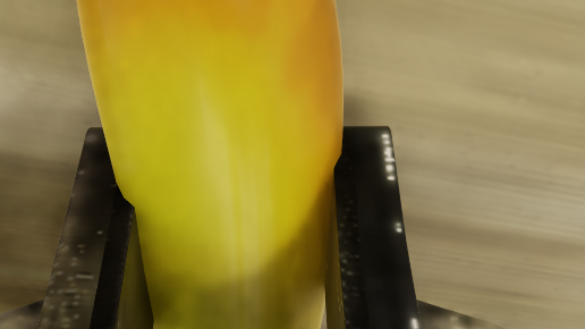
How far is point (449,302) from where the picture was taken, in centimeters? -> About 14.4 cm from the camera.
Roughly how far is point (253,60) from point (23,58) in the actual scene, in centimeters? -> They're about 5.3 cm apart.
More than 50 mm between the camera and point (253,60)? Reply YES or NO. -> YES
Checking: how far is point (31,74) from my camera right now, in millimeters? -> Looks like 101 mm.
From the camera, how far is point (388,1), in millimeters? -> Maybe 96 mm.
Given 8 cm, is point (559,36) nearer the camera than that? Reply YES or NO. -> NO
